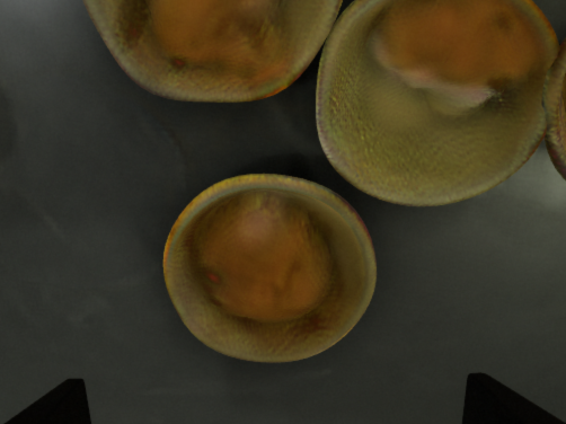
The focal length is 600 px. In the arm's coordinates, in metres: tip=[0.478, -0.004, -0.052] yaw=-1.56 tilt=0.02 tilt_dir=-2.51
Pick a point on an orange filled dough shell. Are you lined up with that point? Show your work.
Orange filled dough shell: pixel (263, 281)
Where the gripper would land: (267, 280)
Gap right in the image: about -0.001 m
Gap up in the image: about 0.000 m
Image right, in the arm's axes = (cos(yaw), sin(yaw)) = (cos(-1.56), sin(-1.56)) = (0.011, -1.000)
Image up, in the arm's axes = (-sin(yaw), cos(yaw)) = (1.000, 0.011)
Move = gap right * image right + gap up * image up = -0.001 * (0.011, -1.000) + 0.000 * (1.000, 0.011) = (0.000, 0.001) m
New position = tip + move = (0.478, -0.004) + (0.000, 0.001) = (0.478, -0.003) m
Length of the move = sqrt(0.000^2 + 0.001^2) = 0.001 m
Lined up (within 0.02 m)? 0.001 < 0.02, so yes
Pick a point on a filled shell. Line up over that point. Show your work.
Filled shell: pixel (468, 121)
Where the gripper would land: (267, 280)
Gap right in the image: about 0.049 m
Gap up in the image: about 0.034 m
Image right, in the arm's axes = (cos(yaw), sin(yaw)) = (cos(-1.56), sin(-1.56)) = (0.011, -1.000)
Image up, in the arm's axes = (-sin(yaw), cos(yaw)) = (1.000, 0.011)
Move = gap right * image right + gap up * image up = 0.049 * (0.011, -1.000) + 0.034 * (1.000, 0.011) = (0.035, -0.049) m
New position = tip + move = (0.478, -0.004) + (0.035, -0.049) = (0.513, -0.053) m
Length of the move = sqrt(0.035^2 + (-0.049)^2) = 0.060 m
Lined up before moving (within 0.02 m)? 0.060 >= 0.02, so no
